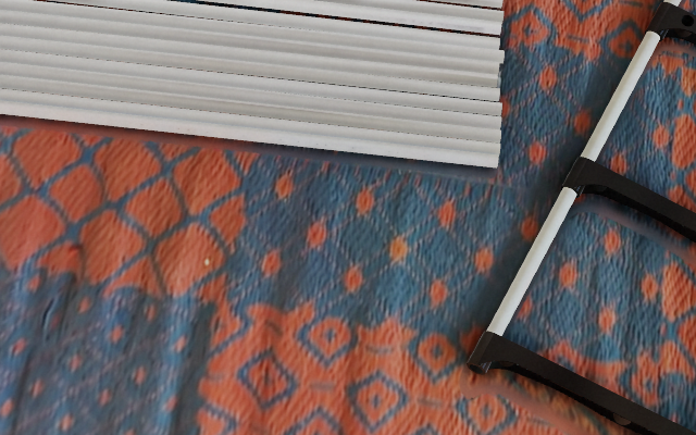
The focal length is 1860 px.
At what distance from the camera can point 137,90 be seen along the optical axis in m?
1.77

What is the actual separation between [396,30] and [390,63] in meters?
0.04

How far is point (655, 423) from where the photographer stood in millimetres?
1678

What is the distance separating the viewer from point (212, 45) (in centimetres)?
179.8

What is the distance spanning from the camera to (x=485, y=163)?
69.98 inches

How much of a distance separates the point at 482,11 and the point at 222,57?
260mm

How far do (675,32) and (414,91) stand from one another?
27.3 centimetres

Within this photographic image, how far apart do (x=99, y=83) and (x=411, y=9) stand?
314 mm

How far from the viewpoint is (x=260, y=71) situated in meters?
1.79

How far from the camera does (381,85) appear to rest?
1797mm

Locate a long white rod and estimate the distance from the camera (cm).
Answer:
(410,87), 179.8 cm

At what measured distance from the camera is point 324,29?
181.6 centimetres

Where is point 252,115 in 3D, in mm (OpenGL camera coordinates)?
(-91, 97, -1781)

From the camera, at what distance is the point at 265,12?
1.81 metres

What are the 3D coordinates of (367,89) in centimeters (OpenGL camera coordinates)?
(1.8, 12.3, -179.3)
